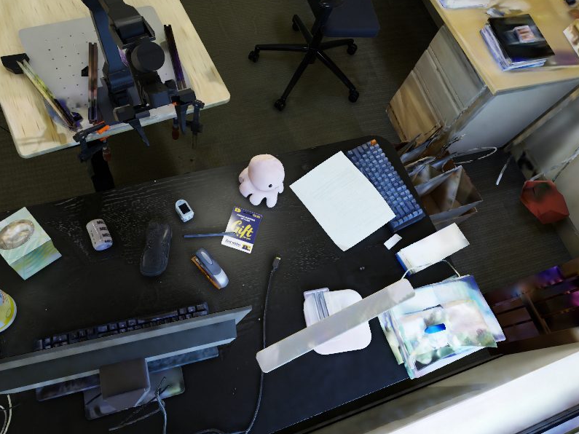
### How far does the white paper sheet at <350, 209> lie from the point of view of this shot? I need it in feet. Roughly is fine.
5 ft

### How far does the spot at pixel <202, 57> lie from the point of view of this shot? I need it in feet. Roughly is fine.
5 ft

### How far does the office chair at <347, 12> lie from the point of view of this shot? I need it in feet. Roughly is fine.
7 ft

